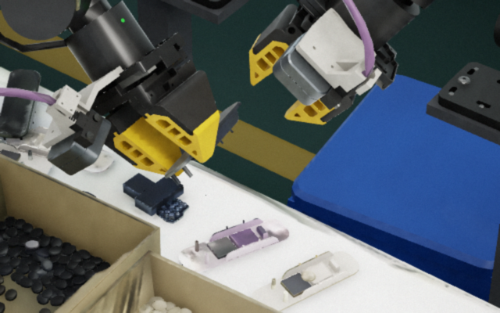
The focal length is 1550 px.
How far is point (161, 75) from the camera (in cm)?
121.7
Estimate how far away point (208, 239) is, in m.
1.36
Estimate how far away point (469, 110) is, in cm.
146.9
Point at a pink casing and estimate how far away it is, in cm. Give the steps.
Position in the image: (218, 252)
Opposite edges: (179, 262), (282, 223)
Size in pixels = √((282 - 179)² + (262 - 223)²) = 110 px
Actual size ≈ 10.1 cm
Distance = focal length × actual size / size in pixels = 1550 × 10.1 / 110 = 142.3 cm
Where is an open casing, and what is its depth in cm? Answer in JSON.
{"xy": [288, 289], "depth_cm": 130.7}
